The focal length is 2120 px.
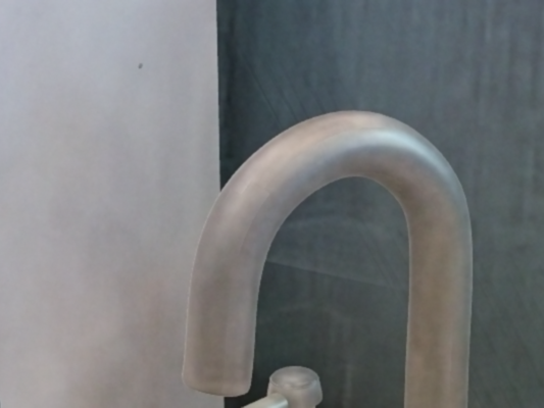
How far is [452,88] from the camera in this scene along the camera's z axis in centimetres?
68.7

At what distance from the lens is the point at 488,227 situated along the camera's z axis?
69.6cm

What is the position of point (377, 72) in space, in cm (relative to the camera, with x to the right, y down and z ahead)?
(3.5, -4.3, 70.0)

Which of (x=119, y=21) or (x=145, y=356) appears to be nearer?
(x=119, y=21)

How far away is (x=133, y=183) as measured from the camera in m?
0.697

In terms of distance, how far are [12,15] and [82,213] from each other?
7.8cm

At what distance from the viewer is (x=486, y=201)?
694 millimetres

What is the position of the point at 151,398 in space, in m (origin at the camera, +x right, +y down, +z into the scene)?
(-0.041, 0.067, 0.730)

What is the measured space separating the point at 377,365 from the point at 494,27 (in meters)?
0.134

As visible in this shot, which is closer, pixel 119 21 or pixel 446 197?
pixel 446 197

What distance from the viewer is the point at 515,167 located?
2.244 ft

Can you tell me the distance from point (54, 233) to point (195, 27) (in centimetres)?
9.5

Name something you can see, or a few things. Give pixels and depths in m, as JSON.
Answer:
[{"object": "spout", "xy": [243, 213], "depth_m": 0.565}]

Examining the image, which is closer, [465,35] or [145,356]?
[465,35]

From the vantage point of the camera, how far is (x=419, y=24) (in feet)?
2.250

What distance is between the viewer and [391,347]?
2.401 ft

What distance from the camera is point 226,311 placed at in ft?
1.863

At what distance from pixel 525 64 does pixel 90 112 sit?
0.452 ft
